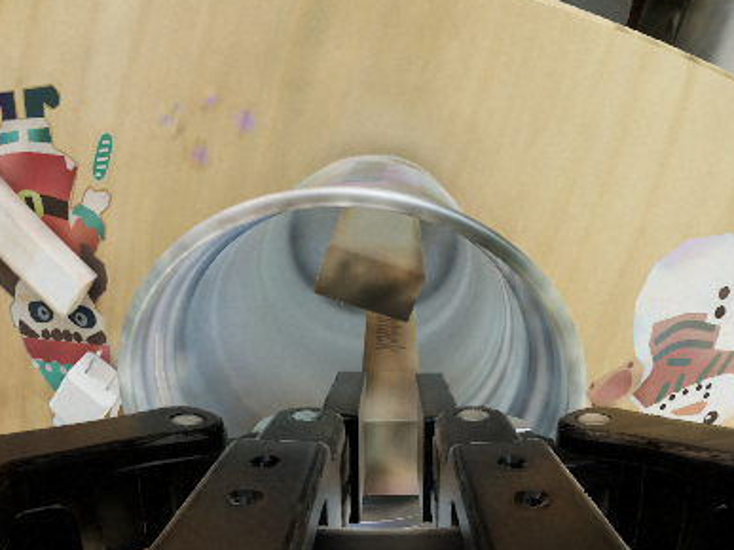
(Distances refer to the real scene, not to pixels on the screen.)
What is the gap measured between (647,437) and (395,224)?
116mm

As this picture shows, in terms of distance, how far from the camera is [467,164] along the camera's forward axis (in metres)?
0.21

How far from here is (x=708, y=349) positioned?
234 millimetres

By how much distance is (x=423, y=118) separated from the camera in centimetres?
20.1

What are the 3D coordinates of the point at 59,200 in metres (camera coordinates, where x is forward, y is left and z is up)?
(0.222, 0.141, 0.029)

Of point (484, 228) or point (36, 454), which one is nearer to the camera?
point (36, 454)

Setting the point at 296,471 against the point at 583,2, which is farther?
the point at 583,2

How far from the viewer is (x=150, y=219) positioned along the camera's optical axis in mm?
222

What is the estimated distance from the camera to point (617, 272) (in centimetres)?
22.0

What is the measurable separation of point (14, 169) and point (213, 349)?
0.16m

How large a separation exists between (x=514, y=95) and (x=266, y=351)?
0.13 meters

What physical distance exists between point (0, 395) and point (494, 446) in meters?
0.32

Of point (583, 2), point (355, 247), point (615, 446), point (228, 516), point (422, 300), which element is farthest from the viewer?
point (583, 2)

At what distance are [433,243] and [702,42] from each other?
708 mm

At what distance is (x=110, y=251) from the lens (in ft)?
0.75

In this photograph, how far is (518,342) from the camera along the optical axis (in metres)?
0.13

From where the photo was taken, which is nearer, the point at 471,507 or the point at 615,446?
the point at 471,507

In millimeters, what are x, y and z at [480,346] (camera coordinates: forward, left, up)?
(164, -34, -22)

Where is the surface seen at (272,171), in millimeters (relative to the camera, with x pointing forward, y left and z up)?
(212, 38, 40)

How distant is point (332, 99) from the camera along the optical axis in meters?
0.20

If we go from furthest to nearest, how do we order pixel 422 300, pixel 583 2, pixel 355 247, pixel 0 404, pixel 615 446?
pixel 583 2, pixel 0 404, pixel 422 300, pixel 355 247, pixel 615 446

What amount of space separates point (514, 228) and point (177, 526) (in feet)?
0.64

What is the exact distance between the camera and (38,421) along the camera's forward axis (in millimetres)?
273
